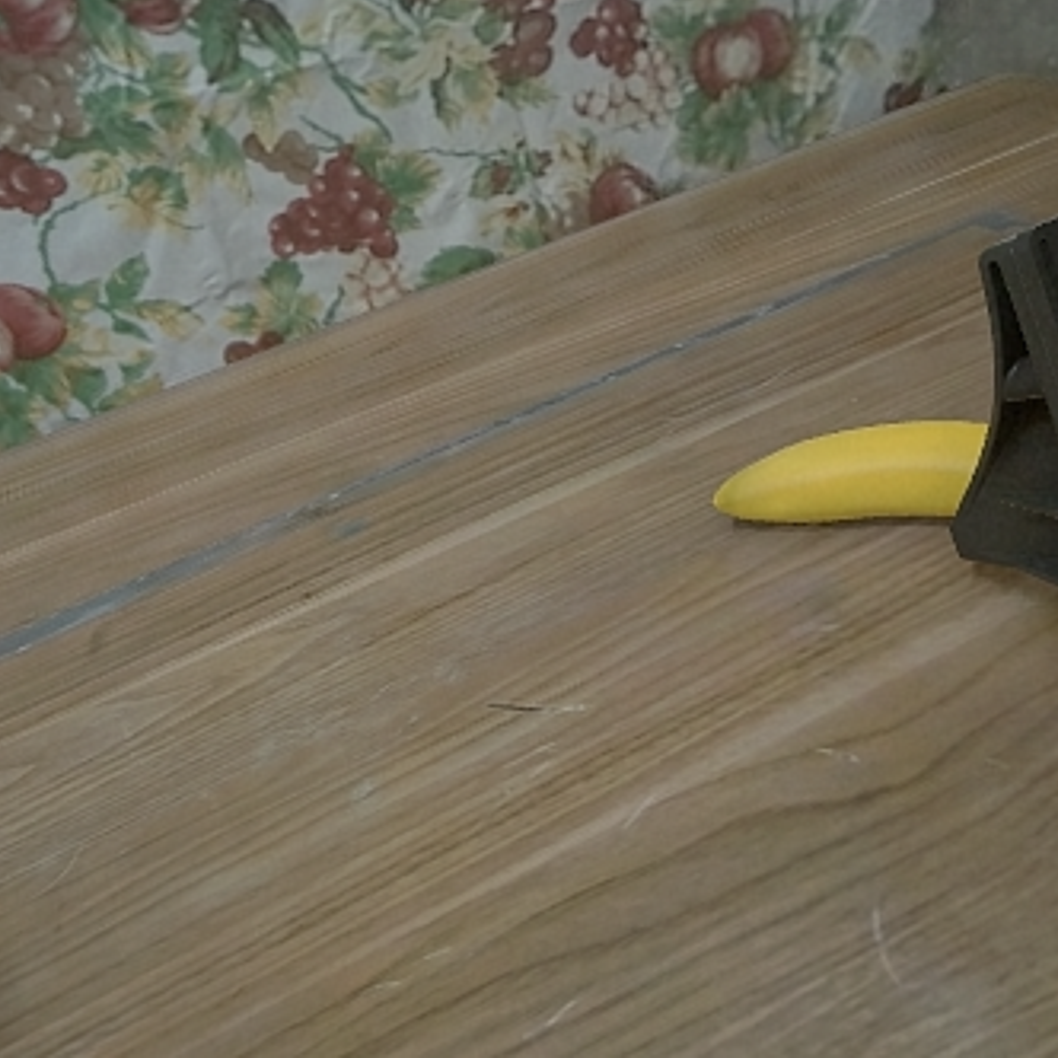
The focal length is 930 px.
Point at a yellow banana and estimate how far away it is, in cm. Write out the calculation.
Location: (925, 463)
Edge pixels: (849, 430), (853, 519)
Size in the image = sqrt((853 - 849)^2 + (519 - 430)^2) = 89 px
Real size ≈ 3.4 cm
Depth = focal length * real size / size in the image = 930 * 3.4 / 89 = 35.5 cm
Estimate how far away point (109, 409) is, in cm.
68.0
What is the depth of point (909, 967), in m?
0.227
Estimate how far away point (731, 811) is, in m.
0.275
